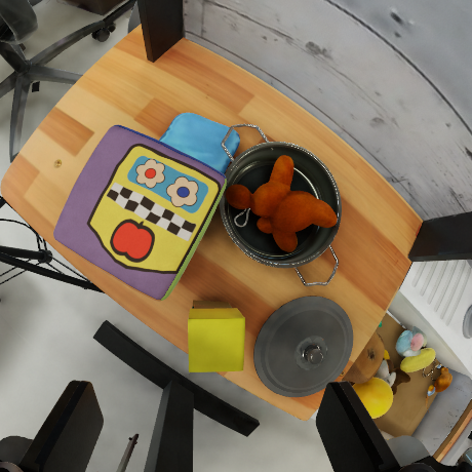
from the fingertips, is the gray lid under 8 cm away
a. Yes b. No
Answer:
b.
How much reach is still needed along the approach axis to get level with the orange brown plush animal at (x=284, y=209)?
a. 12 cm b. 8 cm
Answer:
a.
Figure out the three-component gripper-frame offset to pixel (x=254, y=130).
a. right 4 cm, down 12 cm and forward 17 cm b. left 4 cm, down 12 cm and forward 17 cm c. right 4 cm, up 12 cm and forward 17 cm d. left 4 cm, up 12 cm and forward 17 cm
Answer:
c.
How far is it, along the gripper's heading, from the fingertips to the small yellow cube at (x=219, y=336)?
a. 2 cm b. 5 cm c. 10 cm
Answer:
b.
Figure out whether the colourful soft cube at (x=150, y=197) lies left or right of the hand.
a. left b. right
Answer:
a.
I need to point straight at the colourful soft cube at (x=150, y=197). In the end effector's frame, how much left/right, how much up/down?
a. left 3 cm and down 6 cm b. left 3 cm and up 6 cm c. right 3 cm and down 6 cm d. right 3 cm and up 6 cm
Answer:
b.
